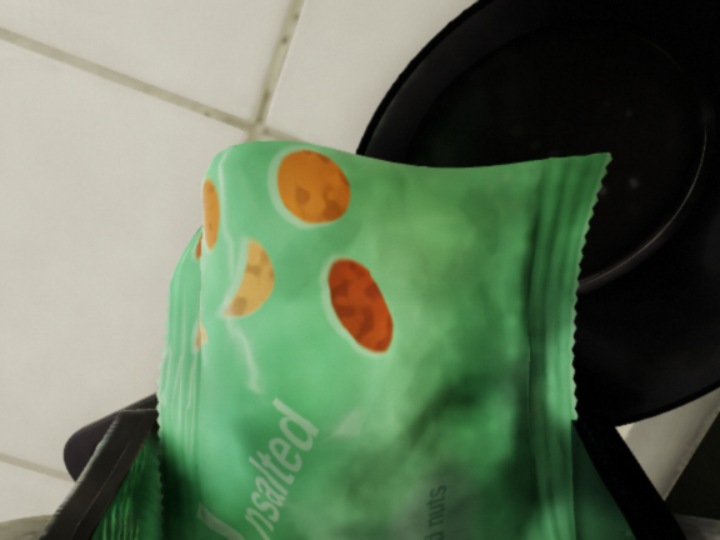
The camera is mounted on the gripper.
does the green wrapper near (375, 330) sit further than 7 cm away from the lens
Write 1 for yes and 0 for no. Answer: 1
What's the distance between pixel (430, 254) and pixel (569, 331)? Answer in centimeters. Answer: 3.0 cm
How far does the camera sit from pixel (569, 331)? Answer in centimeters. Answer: 11.9 cm
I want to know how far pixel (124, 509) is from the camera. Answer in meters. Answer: 0.105 m
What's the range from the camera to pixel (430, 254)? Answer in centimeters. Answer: 10.6 cm
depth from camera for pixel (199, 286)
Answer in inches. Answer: 4.3 in
